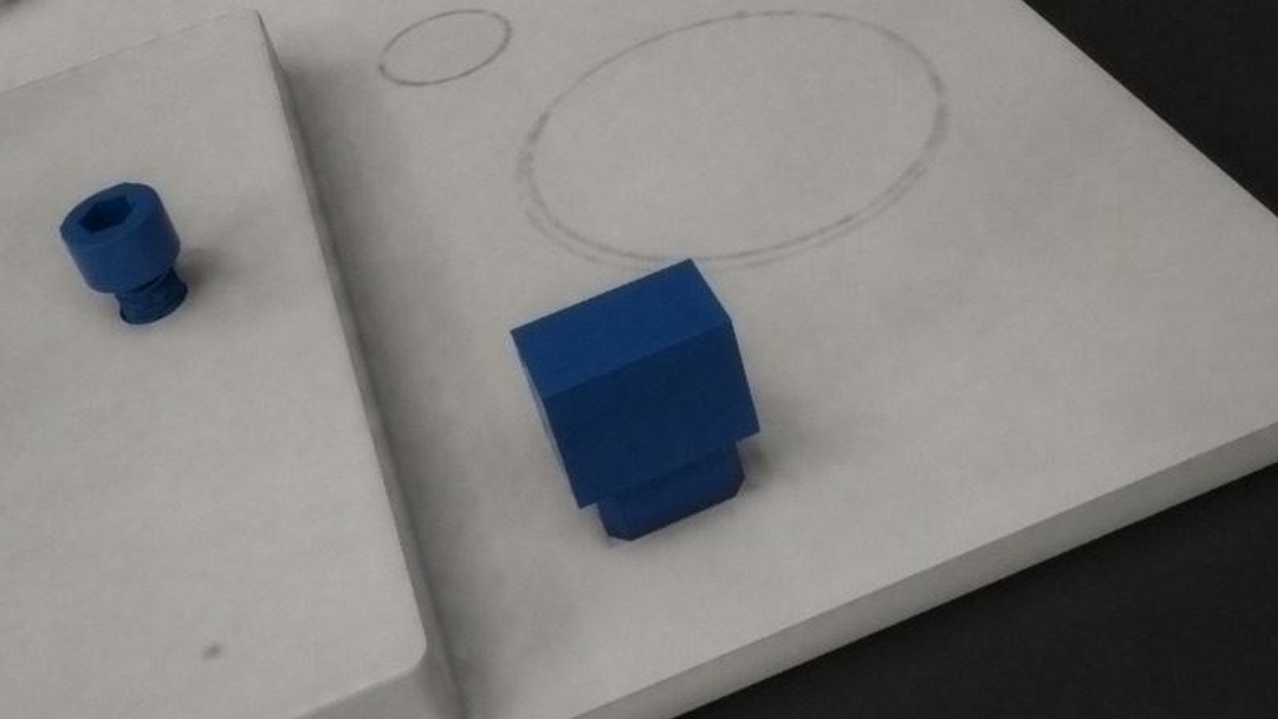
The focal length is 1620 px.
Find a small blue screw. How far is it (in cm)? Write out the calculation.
Pixel: (133, 238)
Endpoints: (97, 192), (161, 318)
Apparent span = sqrt((161 - 97)^2 + (318 - 192)^2) = 141 px
True span: about 1.8 cm
Depth = focal length * true span / apparent span = 1620 * 1.8 / 141 = 20.7 cm
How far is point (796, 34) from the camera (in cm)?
25.7
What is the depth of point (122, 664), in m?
0.16
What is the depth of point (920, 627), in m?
0.17
